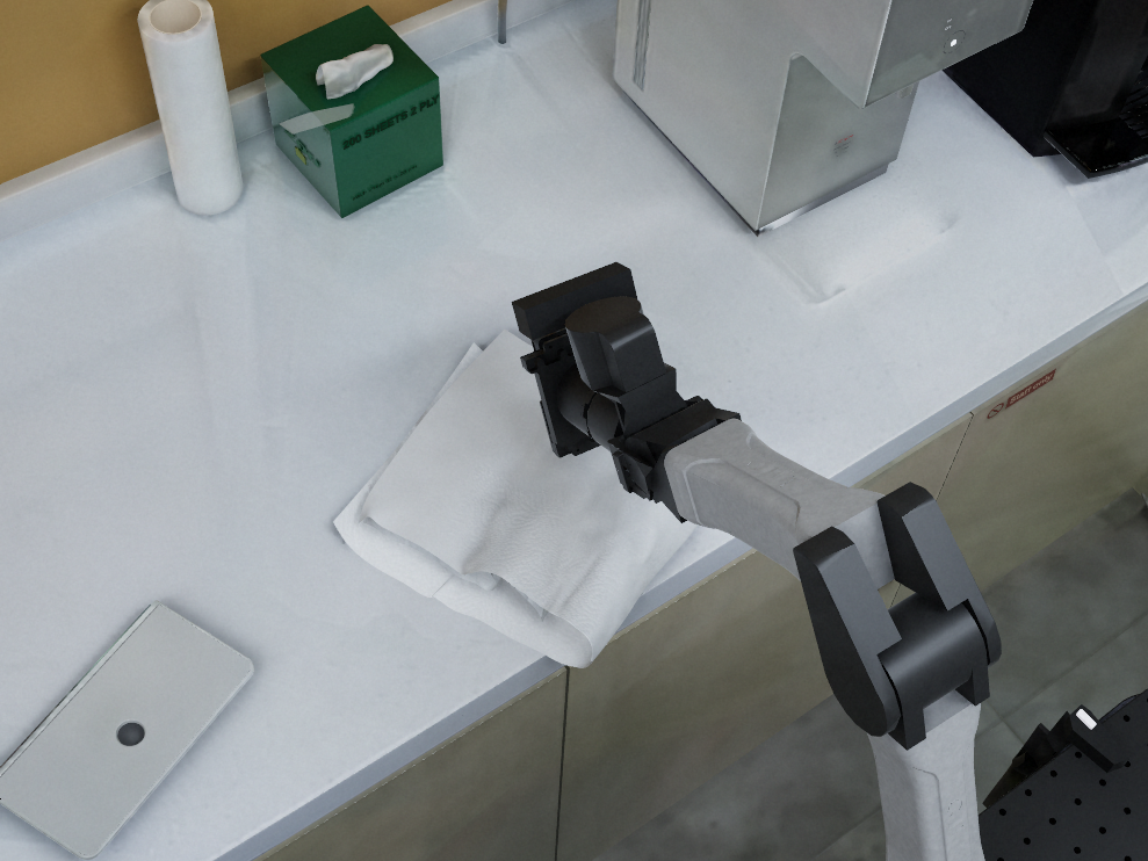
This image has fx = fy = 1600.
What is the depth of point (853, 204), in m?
1.571
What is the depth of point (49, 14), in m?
1.307
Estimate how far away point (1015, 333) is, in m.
1.506
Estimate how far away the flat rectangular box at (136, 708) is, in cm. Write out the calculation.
True size ≈ 18.0 cm
Opposite edges: (35, 828), (203, 630)
Apparent size = √((203 - 35)² + (828 - 630)²) = 260 px
Depth = focal length × true size / apparent size = 1600 × 18.0 / 260 = 110.8 cm
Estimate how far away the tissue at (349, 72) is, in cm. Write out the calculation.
True size ≈ 7.0 cm
Opposite edges: (319, 84), (393, 57)
Apparent size = √((393 - 319)² + (84 - 57)²) = 79 px
Depth = focal length × true size / apparent size = 1600 × 7.0 / 79 = 141.8 cm
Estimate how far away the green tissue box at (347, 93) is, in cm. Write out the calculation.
True size ≈ 16.1 cm
Opposite edges: (314, 29), (398, 189)
Apparent size = √((398 - 314)² + (189 - 29)²) = 181 px
Depth = focal length × true size / apparent size = 1600 × 16.1 / 181 = 142.3 cm
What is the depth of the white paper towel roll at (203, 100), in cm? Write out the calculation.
True size ≈ 5.9 cm
Opposite edges: (158, 109), (228, 96)
Apparent size = √((228 - 158)² + (109 - 96)²) = 71 px
Depth = focal length × true size / apparent size = 1600 × 5.9 / 71 = 133.0 cm
